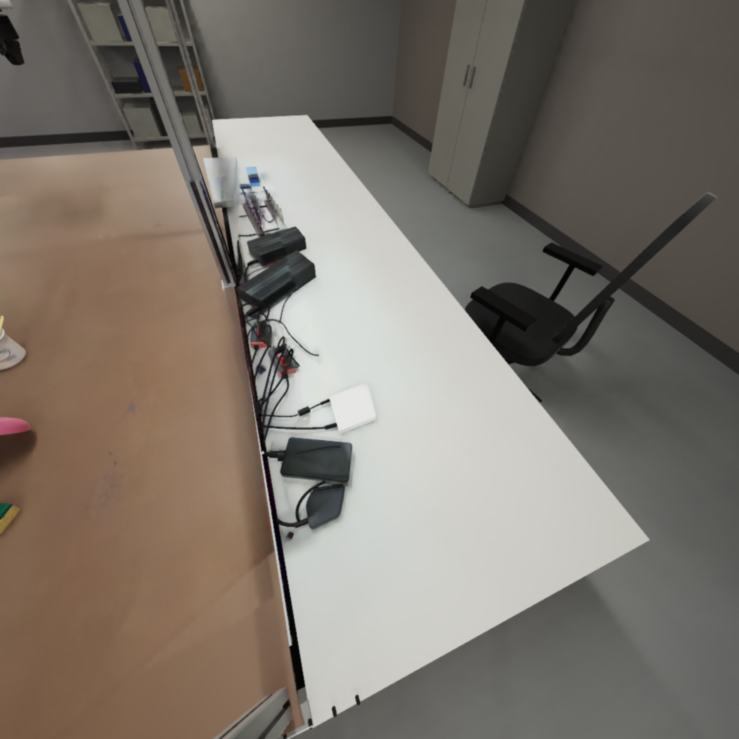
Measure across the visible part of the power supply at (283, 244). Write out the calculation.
Actual size ≈ 23.0 cm
Edges: (251, 254), (305, 238)
Size in the image = √((305 − 251)² + (254 − 238)²) = 56 px
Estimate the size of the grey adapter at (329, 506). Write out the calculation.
Actual size ≈ 7.8 cm
Edges: (306, 511), (342, 504)
Size in the image = √((342 − 306)² + (511 − 504)²) = 37 px
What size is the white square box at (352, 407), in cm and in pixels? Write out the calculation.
Actual size ≈ 11.4 cm
Edges: (333, 415), (372, 400)
Size in the image = √((372 − 333)² + (415 − 400)²) = 42 px
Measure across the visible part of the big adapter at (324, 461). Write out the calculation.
Actual size ≈ 15.7 cm
Edges: (283, 458), (350, 464)
Size in the image = √((350 − 283)² + (464 − 458)²) = 67 px
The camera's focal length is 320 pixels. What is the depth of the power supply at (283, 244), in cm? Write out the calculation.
Depth = focal length × actual size ÷ size in the image = 320 × 23.0 ÷ 56 = 131.4 cm
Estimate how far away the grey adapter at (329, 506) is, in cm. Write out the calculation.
Depth = focal length × actual size ÷ size in the image = 320 × 7.8 ÷ 37 = 67.5 cm
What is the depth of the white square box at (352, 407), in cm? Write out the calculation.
Depth = focal length × actual size ÷ size in the image = 320 × 11.4 ÷ 42 = 86.9 cm
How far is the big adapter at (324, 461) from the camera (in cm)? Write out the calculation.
Depth = focal length × actual size ÷ size in the image = 320 × 15.7 ÷ 67 = 75.0 cm
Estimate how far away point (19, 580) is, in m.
0.596
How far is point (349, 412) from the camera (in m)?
0.848
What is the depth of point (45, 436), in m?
0.777
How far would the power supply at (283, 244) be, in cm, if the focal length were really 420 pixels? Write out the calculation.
Depth = focal length × actual size ÷ size in the image = 420 × 23.0 ÷ 56 = 172.5 cm
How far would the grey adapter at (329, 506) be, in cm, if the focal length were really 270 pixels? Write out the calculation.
Depth = focal length × actual size ÷ size in the image = 270 × 7.8 ÷ 37 = 56.9 cm
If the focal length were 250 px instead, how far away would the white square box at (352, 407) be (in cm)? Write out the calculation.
Depth = focal length × actual size ÷ size in the image = 250 × 11.4 ÷ 42 = 67.9 cm
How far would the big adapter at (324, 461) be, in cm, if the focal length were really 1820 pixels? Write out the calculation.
Depth = focal length × actual size ÷ size in the image = 1820 × 15.7 ÷ 67 = 426.5 cm
